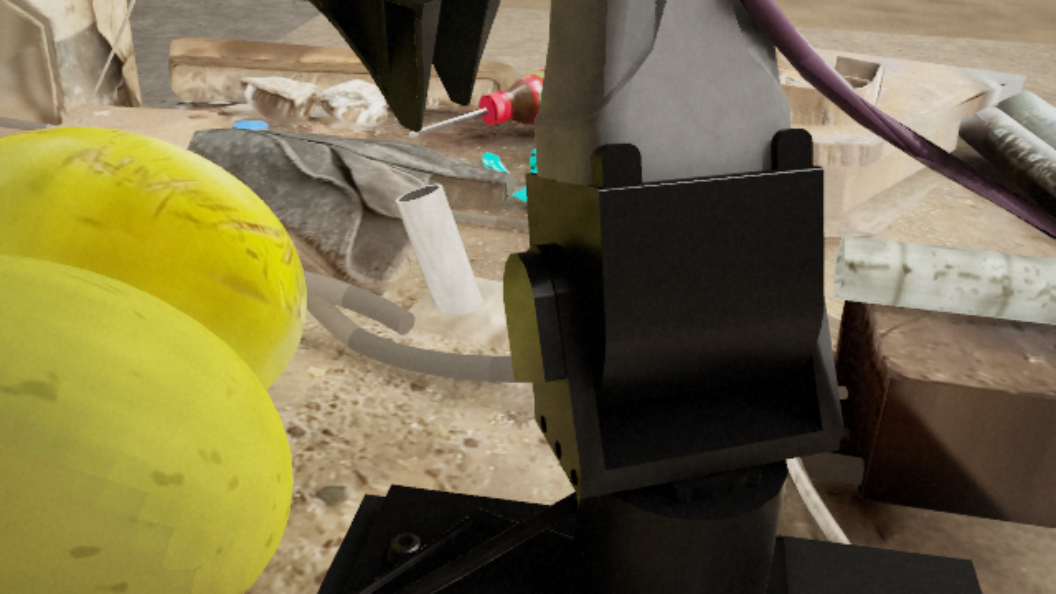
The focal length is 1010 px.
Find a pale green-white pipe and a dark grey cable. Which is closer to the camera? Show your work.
Pale green-white pipe: at (956, 284), depth ≈ 50.0 cm
Dark grey cable: at (377, 348), depth ≈ 58.5 cm
Compare the depths: 50.0 < 58.5
Answer: pale green-white pipe
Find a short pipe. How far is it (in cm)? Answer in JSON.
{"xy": [433, 236], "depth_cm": 62.1}
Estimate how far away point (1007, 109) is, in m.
0.959
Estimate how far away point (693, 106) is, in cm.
26.5
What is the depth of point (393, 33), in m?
0.548
